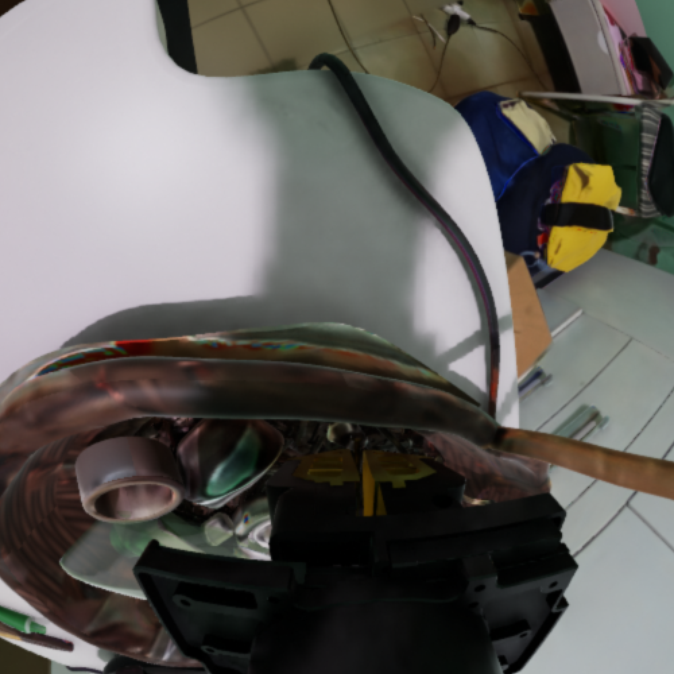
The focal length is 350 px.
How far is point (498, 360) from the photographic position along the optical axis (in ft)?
0.589

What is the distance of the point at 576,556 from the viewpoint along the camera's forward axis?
40.1 centimetres

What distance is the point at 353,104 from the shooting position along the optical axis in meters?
0.109

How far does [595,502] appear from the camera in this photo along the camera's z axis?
0.455m

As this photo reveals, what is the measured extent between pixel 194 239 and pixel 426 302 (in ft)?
0.348

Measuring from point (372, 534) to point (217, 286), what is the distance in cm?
10.1

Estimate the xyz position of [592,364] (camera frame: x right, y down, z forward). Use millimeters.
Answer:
(615, 67, 683)

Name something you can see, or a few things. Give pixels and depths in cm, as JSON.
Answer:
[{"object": "brown tape roll", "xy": [142, 460], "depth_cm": 10.2}, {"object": "long black cord", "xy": [467, 247], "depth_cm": 14.1}]

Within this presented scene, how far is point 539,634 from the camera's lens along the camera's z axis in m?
0.062

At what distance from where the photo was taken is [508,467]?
16.5 centimetres

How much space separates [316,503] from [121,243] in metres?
0.108

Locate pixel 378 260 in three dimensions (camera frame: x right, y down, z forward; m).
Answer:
(0.017, -0.032, 0.144)

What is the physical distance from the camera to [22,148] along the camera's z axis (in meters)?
0.076

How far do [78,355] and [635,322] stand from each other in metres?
1.075

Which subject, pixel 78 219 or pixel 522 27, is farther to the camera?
pixel 522 27

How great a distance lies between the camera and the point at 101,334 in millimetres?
117

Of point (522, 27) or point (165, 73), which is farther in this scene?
point (522, 27)

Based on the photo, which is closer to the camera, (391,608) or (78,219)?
(391,608)
